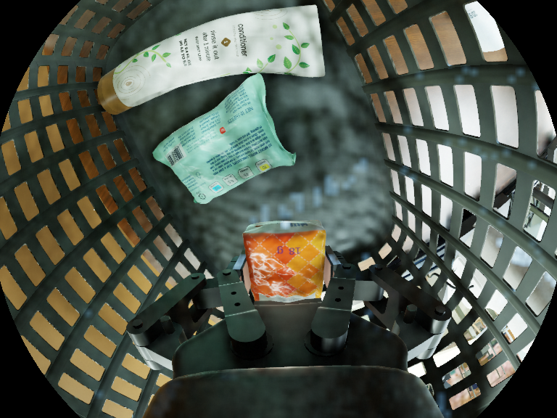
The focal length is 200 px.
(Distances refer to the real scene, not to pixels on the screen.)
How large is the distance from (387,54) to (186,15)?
7.40 inches

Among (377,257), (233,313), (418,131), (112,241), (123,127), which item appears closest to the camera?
(233,313)

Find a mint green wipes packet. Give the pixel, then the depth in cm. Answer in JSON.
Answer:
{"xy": [228, 149], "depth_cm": 15.7}

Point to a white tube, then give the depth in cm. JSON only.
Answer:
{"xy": [140, 80], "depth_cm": 11.2}

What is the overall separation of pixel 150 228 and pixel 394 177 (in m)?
0.35

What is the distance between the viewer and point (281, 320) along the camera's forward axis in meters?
0.07

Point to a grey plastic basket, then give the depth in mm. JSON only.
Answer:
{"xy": [360, 220], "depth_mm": 216}

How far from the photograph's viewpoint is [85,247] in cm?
9.5

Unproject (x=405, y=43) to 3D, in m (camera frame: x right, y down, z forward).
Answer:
(0.072, -0.093, 0.067)

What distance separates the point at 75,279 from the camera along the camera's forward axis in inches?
5.91

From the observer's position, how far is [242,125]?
0.14m

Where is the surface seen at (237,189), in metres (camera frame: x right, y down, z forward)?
(-0.042, -0.020, 0.200)

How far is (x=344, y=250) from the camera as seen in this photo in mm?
235

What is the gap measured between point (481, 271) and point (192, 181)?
23.6 cm

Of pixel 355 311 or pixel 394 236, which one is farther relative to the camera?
pixel 394 236

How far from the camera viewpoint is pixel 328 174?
192mm

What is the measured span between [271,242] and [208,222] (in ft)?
0.41

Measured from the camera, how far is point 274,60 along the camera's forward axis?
0.13m

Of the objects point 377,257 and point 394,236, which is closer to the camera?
point 377,257

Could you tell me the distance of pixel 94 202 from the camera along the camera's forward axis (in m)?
0.11
